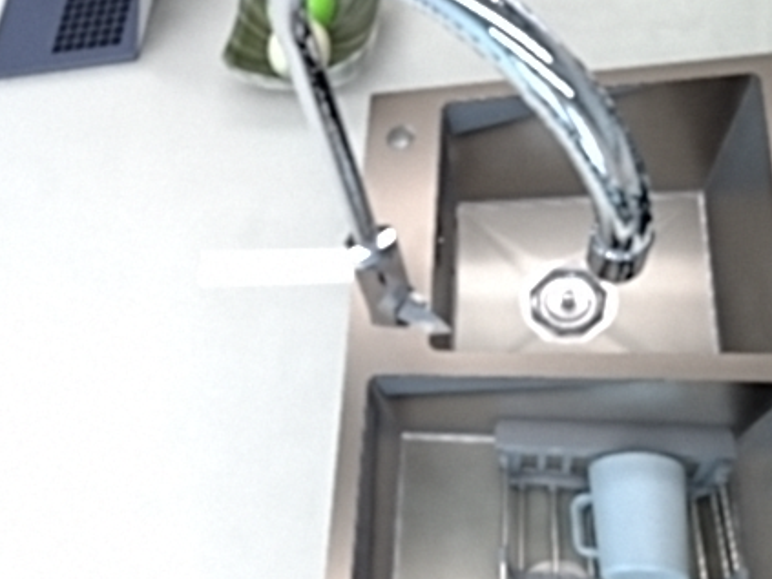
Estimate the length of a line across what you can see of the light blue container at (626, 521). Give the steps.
Real span ~ 10.9 cm
Opposite edges: (573, 522), (685, 522)
Span in the image = 685 - 573 = 112 px
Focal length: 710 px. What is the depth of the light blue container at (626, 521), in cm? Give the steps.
Depth = focal length * real span / span in the image = 710 * 10.9 / 112 = 69.1 cm
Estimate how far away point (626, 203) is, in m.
0.263
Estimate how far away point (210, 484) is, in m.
0.693
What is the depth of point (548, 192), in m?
0.910
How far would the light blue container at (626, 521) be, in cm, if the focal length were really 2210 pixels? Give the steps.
Depth = focal length * real span / span in the image = 2210 * 10.9 / 112 = 215.1 cm
